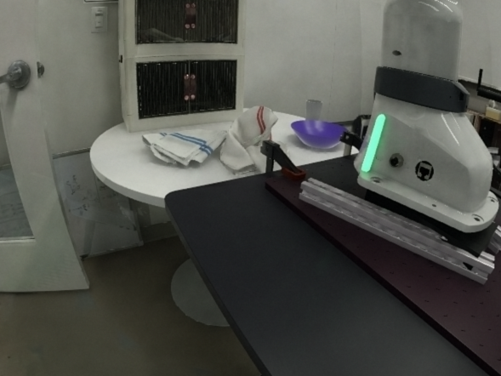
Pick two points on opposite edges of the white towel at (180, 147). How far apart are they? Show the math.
Physical size ≈ 19.8 cm
Edges: (152, 150), (221, 144)
Size in pixels = √((221 − 152)² + (150 − 144)²) = 69 px
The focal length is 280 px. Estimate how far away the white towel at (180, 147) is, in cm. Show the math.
Distance from the camera = focal length × physical size ÷ size in pixels = 280 × 19.8 ÷ 69 = 80.3 cm
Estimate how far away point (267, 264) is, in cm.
27.9
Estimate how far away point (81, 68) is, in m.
1.064
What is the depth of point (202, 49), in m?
0.975
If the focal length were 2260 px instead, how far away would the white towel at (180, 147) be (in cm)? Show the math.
Distance from the camera = focal length × physical size ÷ size in pixels = 2260 × 19.8 ÷ 69 = 648.5 cm
